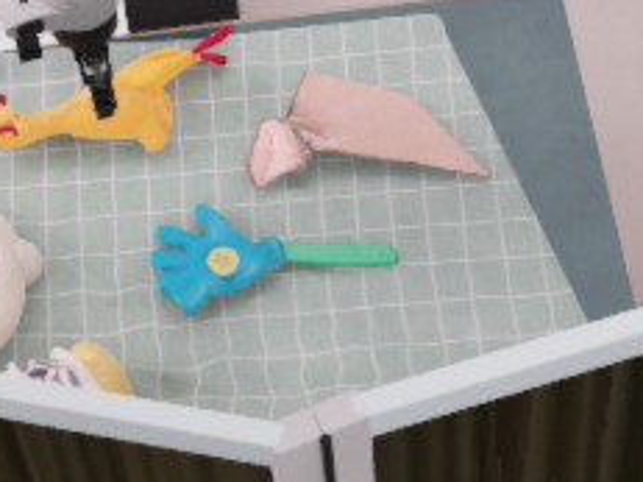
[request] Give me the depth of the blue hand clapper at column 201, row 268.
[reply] Maybe 2.97 m.
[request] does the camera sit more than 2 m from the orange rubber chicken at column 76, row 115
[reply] Yes.
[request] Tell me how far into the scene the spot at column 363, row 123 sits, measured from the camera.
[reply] It's about 3.05 m away.
